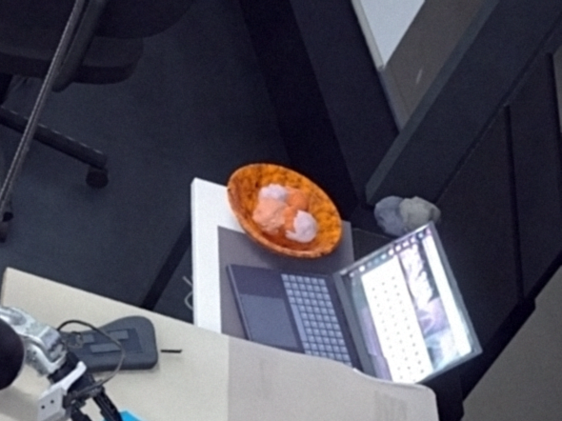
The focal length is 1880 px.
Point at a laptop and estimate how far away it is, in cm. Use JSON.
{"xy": [401, 284], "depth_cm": 358.2}
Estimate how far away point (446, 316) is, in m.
3.49
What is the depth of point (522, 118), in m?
4.02
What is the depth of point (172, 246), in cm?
382.8
